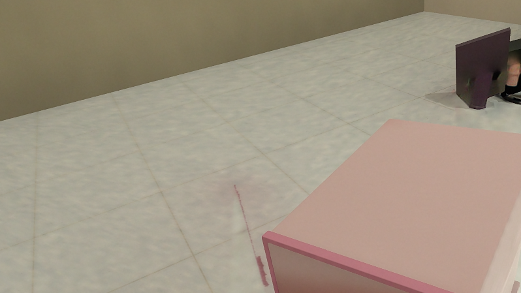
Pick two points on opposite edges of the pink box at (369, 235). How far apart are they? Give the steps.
True span ≈ 25.4 cm
Endpoints: (276, 225), (516, 253)
Apparent span = √((516 - 276)² + (253 - 225)²) = 242 px
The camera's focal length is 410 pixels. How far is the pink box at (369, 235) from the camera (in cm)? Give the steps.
Distance from the camera = focal length · true span / apparent span = 410 · 25.4 / 242 = 43.0 cm
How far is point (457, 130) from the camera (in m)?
0.546
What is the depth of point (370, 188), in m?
0.459
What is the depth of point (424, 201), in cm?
42.4
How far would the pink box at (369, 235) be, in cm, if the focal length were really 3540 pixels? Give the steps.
Distance from the camera = focal length · true span / apparent span = 3540 · 25.4 / 242 = 371.6 cm
